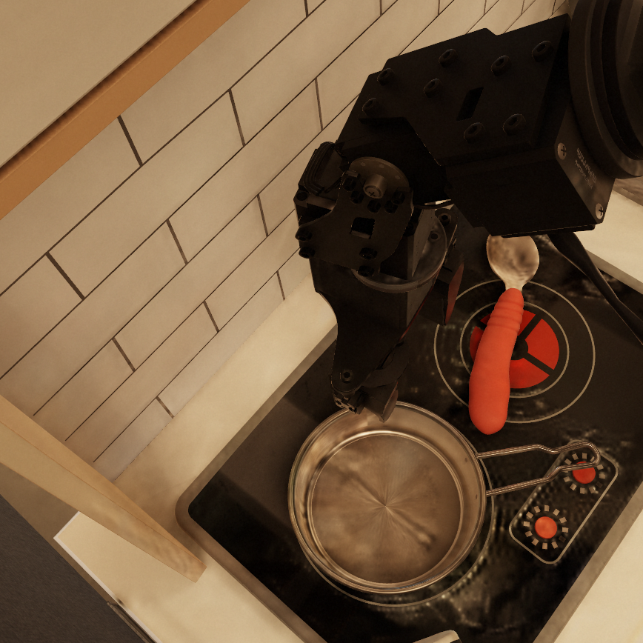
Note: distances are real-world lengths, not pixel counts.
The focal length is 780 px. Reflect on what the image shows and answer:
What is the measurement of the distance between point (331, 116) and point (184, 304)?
122mm

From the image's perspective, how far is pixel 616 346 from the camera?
446 millimetres

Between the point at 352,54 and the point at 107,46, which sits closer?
the point at 107,46

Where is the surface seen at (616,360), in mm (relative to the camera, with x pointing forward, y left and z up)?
(443, -168, -22)

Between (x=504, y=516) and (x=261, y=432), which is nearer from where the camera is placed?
(x=504, y=516)

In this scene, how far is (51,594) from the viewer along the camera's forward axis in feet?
2.957

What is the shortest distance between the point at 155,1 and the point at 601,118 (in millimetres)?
106

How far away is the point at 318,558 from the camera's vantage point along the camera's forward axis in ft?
1.232

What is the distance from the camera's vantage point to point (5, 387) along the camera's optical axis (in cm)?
31.4

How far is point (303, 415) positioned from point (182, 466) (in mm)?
74

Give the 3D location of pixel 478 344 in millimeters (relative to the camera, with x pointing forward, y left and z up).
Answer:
(454, -92, -13)

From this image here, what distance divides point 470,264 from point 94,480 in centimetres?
27.1

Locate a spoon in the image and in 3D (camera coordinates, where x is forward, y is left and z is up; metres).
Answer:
[501,330], at (0.439, -0.102, -0.005)

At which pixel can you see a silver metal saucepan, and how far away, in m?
[417,532], 0.407 m

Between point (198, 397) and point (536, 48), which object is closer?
point (536, 48)

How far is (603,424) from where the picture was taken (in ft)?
1.400

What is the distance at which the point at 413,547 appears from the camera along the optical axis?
404 millimetres

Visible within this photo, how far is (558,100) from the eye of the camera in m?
0.185

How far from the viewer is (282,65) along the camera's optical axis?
1.109 ft
